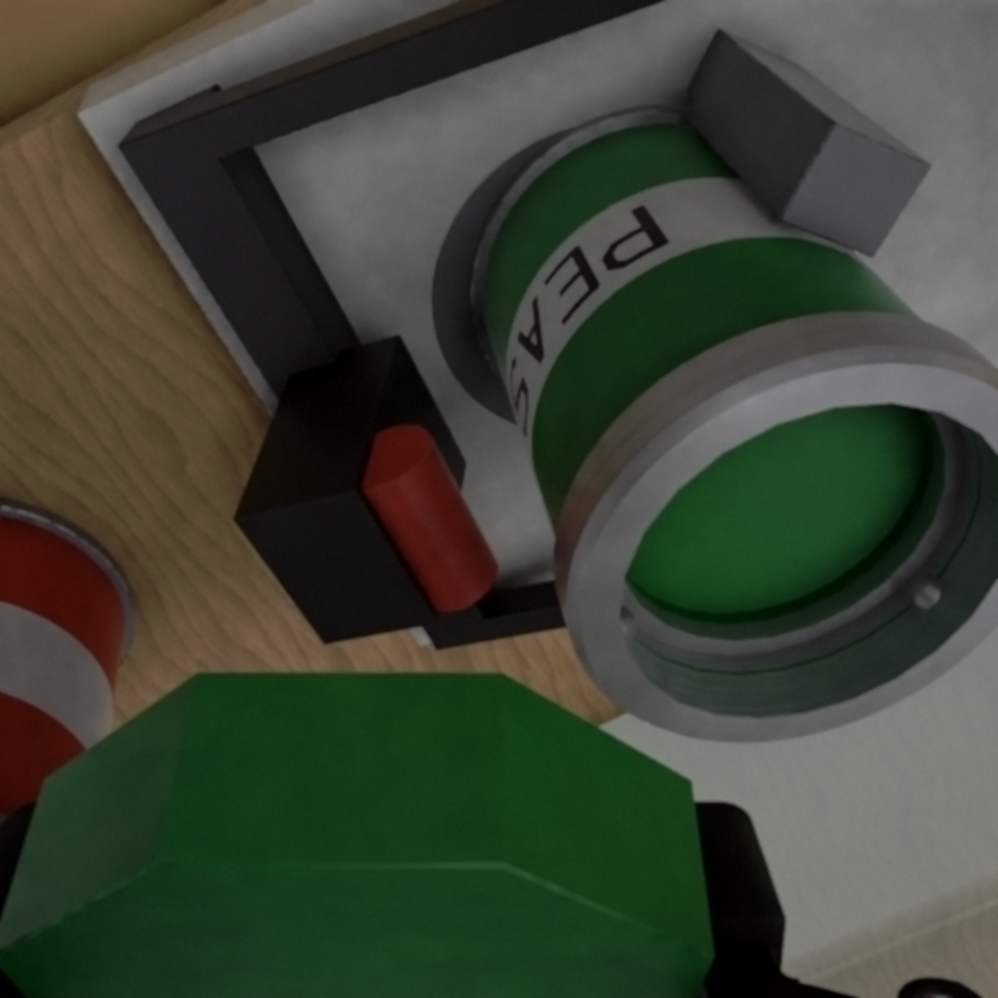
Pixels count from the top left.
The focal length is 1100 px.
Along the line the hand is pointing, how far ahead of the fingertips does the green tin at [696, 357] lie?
0.4 in
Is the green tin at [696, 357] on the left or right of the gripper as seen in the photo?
right
